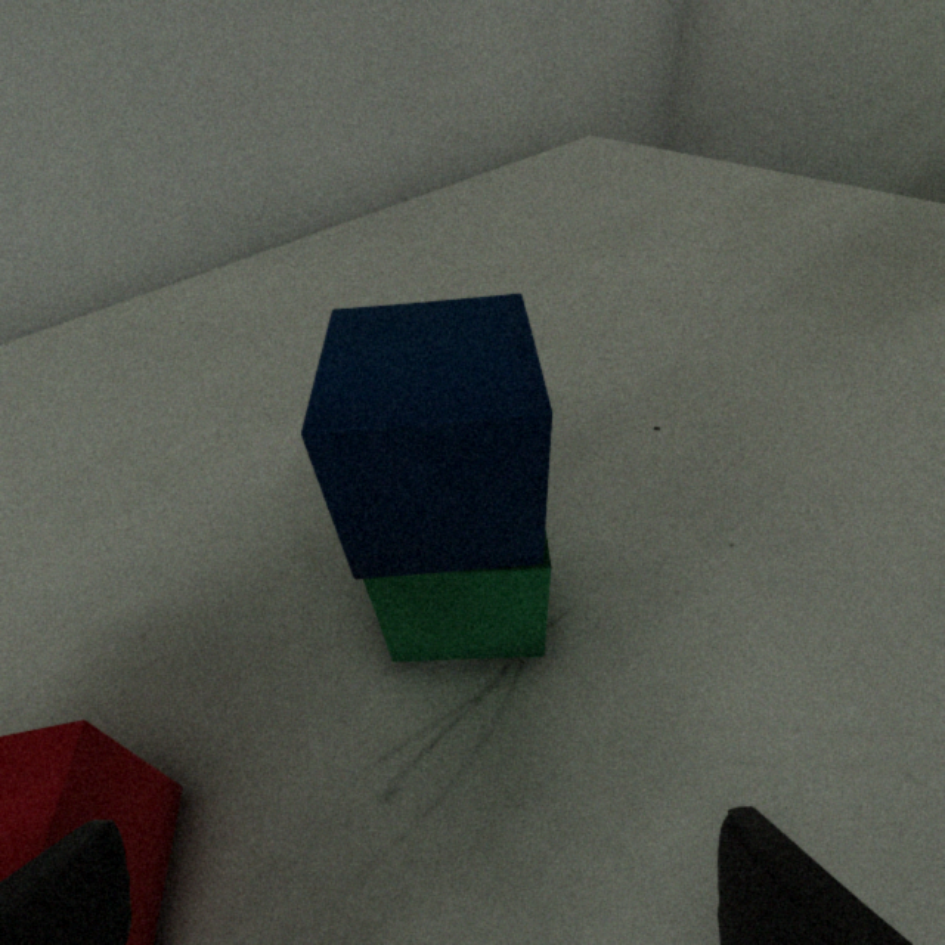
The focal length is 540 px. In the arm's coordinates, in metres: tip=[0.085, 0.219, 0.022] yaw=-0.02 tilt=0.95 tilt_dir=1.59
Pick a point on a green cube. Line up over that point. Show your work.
Green cube: at (459, 631)
Spot straight below the gripper: (454, 927)
Error right in the image: about 0.002 m
Error up in the image: about 0.066 m
Image right, in the arm's axes = (cos(yaw), sin(yaw)) = (cos(-0.02), sin(-0.02)) = (1.000, -0.020)
Image up, in the arm's axes = (-sin(yaw), cos(yaw)) = (0.020, 1.000)
Move = error right * image right + error up * image up = 0.002 * (1.000, -0.020) + 0.066 * (0.020, 1.000) = (0.003, 0.066) m
Target = tip + move = (0.085, 0.219) + (0.003, 0.066) = (0.088, 0.285) m
Distance to move = sqrt(0.003^2 + 0.066^2) = 0.066 m
Already lined up (within 0.02 m)? 0.066 >= 0.02, so no
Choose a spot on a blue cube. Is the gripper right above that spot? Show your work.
Blue cube: at (456, 402)
Spot straight below the gripper: (454, 927)
Error right in the image: about 0.007 m
Error up in the image: about 0.072 m
Image right, in the arm's axes = (cos(yaw), sin(yaw)) = (cos(-0.02), sin(-0.02)) = (1.000, -0.020)
Image up, in the arm's axes = (-sin(yaw), cos(yaw)) = (0.020, 1.000)
Move = error right * image right + error up * image up = 0.007 * (1.000, -0.020) + 0.072 * (0.020, 1.000) = (0.008, 0.072) m
Target = tip + move = (0.085, 0.219) + (0.008, 0.072) = (0.093, 0.291) m
Distance to move = sqrt(0.008^2 + 0.072^2) = 0.072 m
Lined up (within 0.02 m)? 0.072 >= 0.02, so no
